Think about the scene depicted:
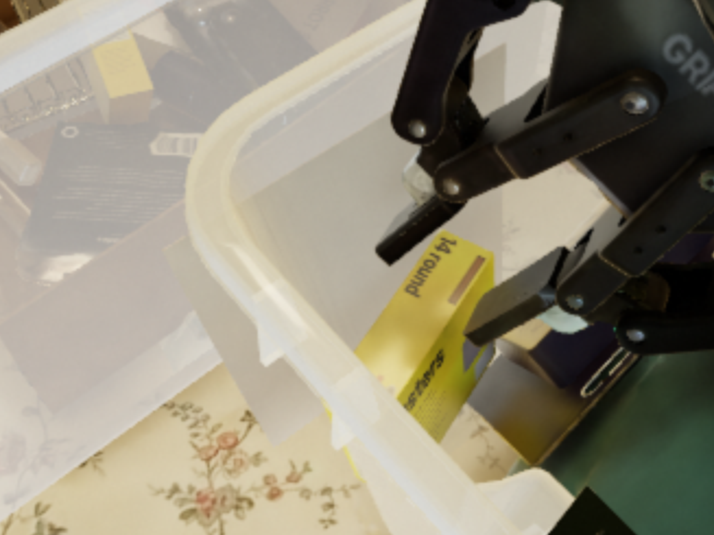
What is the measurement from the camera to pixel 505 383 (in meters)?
0.373

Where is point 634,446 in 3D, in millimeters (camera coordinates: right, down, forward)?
(82, 53, 250)

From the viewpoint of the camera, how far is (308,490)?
42.4 cm

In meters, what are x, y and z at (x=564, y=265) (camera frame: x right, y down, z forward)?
(0.061, 0.000, 0.252)

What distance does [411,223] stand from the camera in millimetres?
251

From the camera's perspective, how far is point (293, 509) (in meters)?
0.414

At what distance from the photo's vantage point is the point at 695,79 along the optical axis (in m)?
0.188

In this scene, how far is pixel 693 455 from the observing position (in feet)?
0.728

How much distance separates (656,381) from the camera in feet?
0.872

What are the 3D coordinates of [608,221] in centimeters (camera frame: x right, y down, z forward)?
(6.9, -1.2, 23.5)

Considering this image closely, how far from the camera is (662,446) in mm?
237

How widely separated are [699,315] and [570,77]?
0.075 meters

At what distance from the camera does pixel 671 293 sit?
25.1 cm
